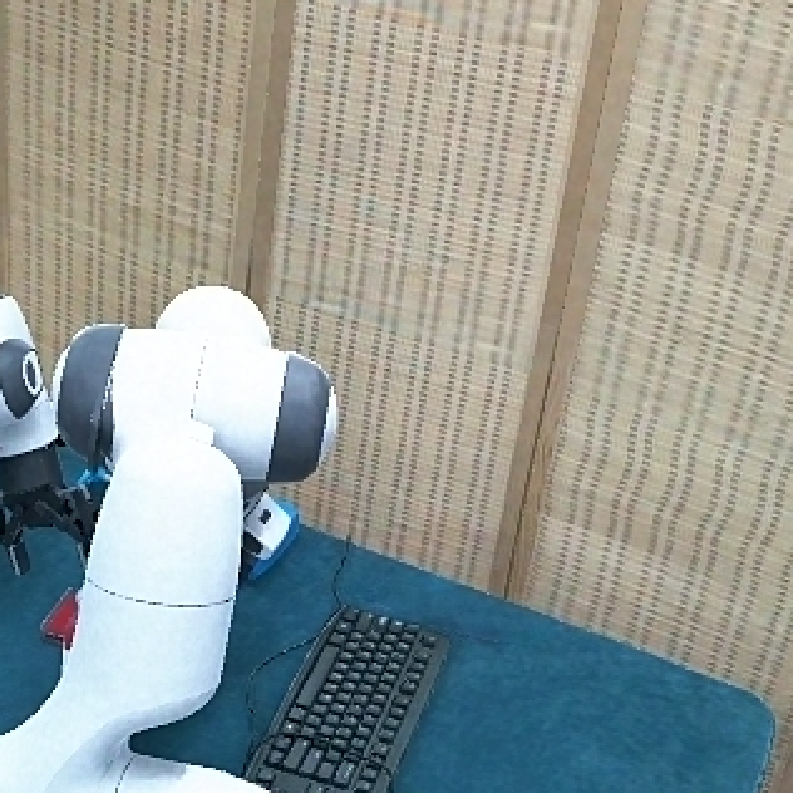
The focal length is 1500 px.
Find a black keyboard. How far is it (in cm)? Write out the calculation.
Position in the image: (382, 711)
Edges: (302, 665), (423, 711)
Apparent size = √((423 − 302)² + (711 − 665)²) = 129 px
Physical size ≈ 15.8 cm
Distance = focal length × physical size / apparent size = 1500 × 15.8 / 129 = 183.7 cm
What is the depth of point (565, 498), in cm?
217.4
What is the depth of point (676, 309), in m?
1.982
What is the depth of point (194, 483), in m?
1.067
